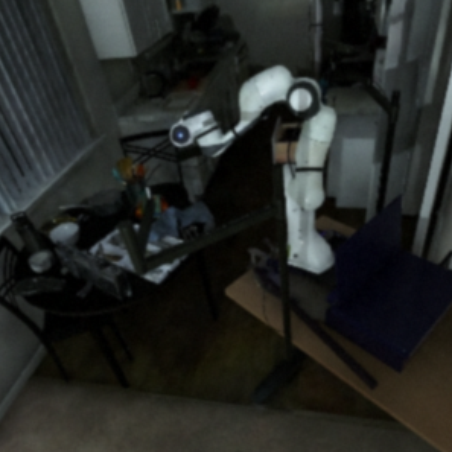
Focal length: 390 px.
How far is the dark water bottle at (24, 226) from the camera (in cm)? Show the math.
Real size ≈ 23.3 cm
Endpoints: (16, 213), (38, 250)
Apparent size = √((38 - 16)² + (250 - 213)²) = 43 px
Depth = focal length × real size / apparent size = 390 × 23.3 / 43 = 211.3 cm
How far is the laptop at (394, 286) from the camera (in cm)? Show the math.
Real size ≈ 39.3 cm
Endpoints: (351, 235), (431, 329)
Apparent size = √((431 - 351)² + (329 - 235)²) = 123 px
Depth = focal length × real size / apparent size = 390 × 39.3 / 123 = 124.6 cm
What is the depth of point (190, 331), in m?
2.553
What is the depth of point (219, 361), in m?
2.348
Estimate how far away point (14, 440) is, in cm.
210.6
